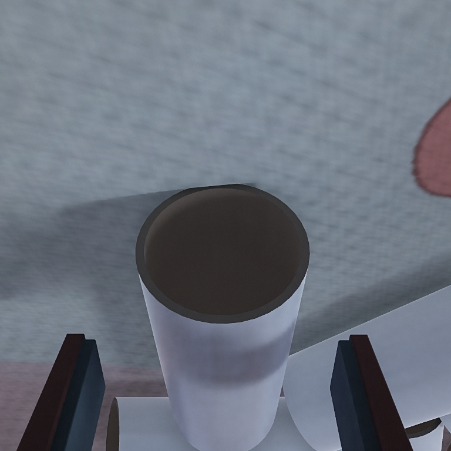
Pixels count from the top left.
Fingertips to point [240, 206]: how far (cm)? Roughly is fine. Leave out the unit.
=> 4
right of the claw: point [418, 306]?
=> yes
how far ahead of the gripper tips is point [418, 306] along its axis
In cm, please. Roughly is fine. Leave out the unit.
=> 4
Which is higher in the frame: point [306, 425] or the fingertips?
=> the fingertips
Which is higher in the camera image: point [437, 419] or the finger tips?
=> the finger tips
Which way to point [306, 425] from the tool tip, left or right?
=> right
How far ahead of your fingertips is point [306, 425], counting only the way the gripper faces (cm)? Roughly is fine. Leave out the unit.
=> 2
